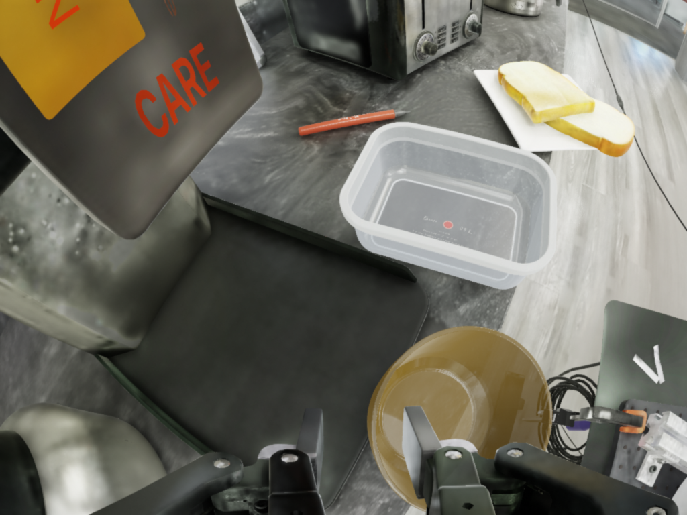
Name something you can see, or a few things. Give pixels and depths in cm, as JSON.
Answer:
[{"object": "red marker", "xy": [338, 123], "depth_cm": 40.2}, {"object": "clear food tub", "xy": [445, 188], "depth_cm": 33.8}]

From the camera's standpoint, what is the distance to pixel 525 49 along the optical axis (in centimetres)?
48.7

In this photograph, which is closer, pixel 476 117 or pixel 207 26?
pixel 207 26

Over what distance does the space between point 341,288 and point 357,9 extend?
0.37m

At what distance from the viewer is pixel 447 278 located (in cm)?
29.0

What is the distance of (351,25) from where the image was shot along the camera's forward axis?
1.295 feet

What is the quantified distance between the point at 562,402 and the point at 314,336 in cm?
110.8

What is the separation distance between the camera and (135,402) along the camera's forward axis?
0.871ft

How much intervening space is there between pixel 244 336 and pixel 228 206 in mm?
141

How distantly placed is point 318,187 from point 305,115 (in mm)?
143

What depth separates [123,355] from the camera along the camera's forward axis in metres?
0.28

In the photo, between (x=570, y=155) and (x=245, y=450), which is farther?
(x=570, y=155)

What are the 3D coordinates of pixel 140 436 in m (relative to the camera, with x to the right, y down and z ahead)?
(-0.188, 0.166, 0.238)

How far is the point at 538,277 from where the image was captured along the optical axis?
1154 mm

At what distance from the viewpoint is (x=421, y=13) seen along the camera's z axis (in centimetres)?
36.7

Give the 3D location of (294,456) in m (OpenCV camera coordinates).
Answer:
(-0.014, 0.057, 0.083)

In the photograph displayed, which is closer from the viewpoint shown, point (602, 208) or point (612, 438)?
point (612, 438)

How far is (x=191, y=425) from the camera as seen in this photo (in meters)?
0.24
